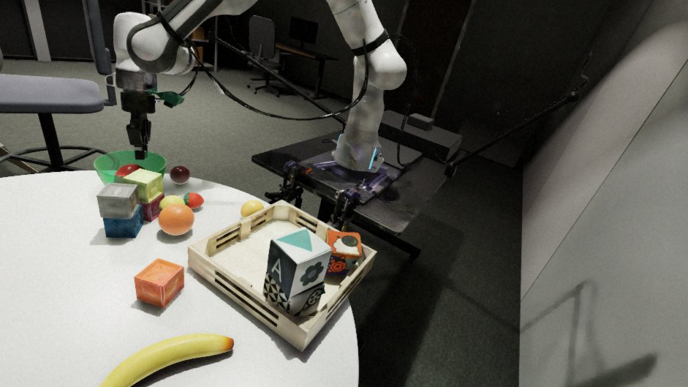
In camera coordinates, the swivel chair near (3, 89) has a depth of 129.4 centimeters.
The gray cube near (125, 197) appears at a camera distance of 60.5 centimeters.
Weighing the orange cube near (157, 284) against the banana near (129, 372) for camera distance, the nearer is the banana.
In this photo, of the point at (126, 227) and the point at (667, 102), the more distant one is the point at (667, 102).
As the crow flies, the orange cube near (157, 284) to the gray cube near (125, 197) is 21.5 centimeters.
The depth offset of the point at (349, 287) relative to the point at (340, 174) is -45.4 centimeters.
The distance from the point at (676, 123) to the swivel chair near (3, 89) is 269.5 centimeters.
